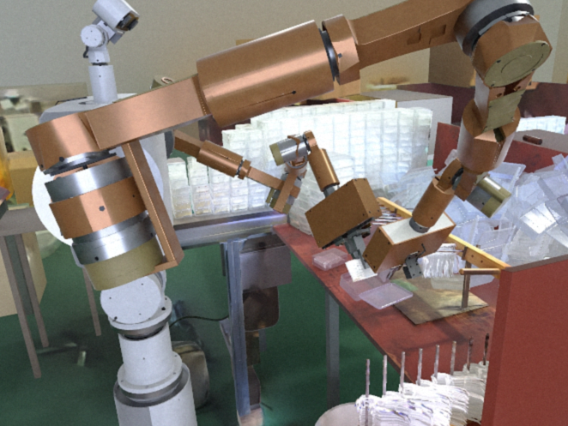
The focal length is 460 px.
The camera sees the white strips located at 383,418 at a depth of sixty-eight centimetres.
For point 180,89 versus point 284,156, closer to the camera is point 180,89.
The camera depth at point 229,344 is one hundred ninety centimetres.
Of point 246,262 and point 493,206, nearest the camera position is point 493,206.
Comparing point 255,141 with point 433,311, the nearer to the camera is point 433,311.
